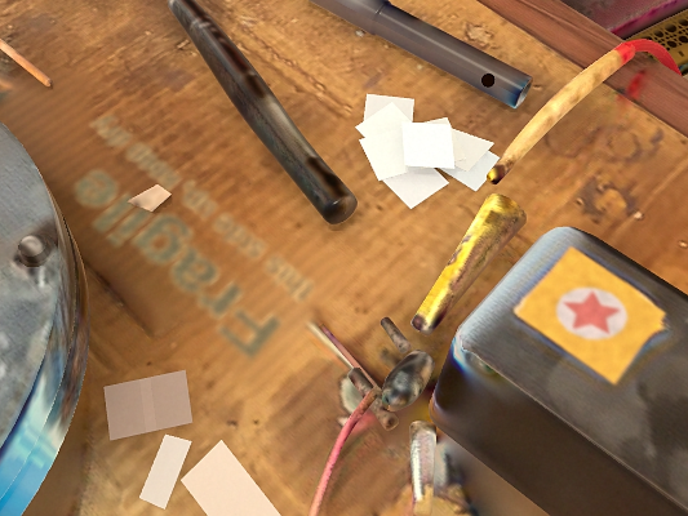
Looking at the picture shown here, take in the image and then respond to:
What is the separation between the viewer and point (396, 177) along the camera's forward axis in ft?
0.97

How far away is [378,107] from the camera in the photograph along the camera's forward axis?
1.029ft

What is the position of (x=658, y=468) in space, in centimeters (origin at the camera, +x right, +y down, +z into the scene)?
(7.5, 5.0, 18.6)

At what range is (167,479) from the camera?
0.24m

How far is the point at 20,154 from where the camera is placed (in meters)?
0.23

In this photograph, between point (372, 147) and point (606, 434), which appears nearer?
point (606, 434)

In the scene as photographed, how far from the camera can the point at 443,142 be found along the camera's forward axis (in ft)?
0.98

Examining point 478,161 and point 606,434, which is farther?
point 478,161

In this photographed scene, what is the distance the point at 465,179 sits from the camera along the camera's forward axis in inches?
11.70

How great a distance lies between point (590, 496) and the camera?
20.9 cm

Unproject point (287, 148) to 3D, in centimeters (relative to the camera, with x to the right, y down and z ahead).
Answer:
(-2.1, -4.0, 28.8)

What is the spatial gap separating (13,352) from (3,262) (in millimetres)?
28

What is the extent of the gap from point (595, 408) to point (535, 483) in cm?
4.6

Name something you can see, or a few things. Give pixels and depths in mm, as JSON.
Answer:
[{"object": "pinkish-grey paper slip", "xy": [151, 395], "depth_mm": 252}, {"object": "grey-purple rod", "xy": [429, 40], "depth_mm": 318}, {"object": "small wooden stick", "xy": [0, 44], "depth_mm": 319}, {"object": "dark brown rod", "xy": [271, 120], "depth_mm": 293}, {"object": "white paper square", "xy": [425, 142], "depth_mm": 297}, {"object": "yellow cylinder", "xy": [501, 210], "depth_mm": 257}]

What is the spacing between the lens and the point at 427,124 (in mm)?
301

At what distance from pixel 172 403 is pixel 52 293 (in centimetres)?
6.3

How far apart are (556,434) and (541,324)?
0.092 feet

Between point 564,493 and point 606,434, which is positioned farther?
point 564,493
